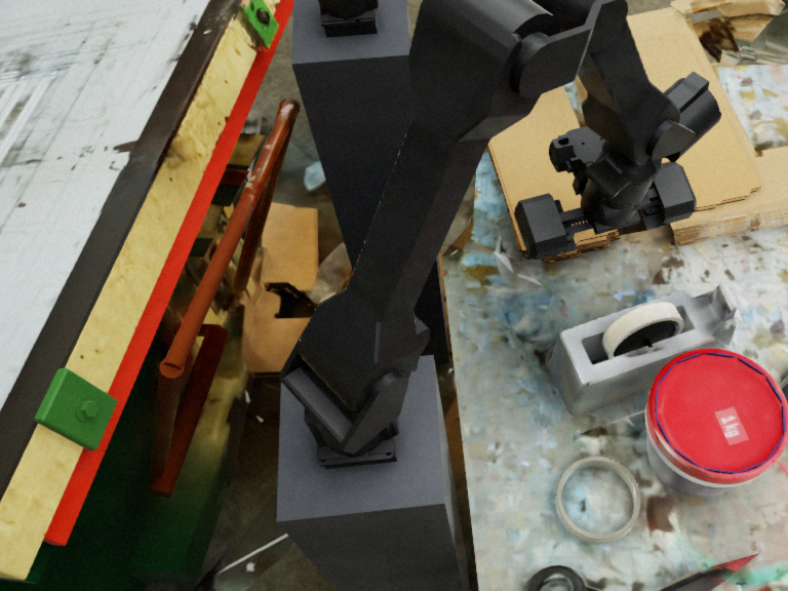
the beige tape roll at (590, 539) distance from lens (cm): 78.2
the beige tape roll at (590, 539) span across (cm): 8.4
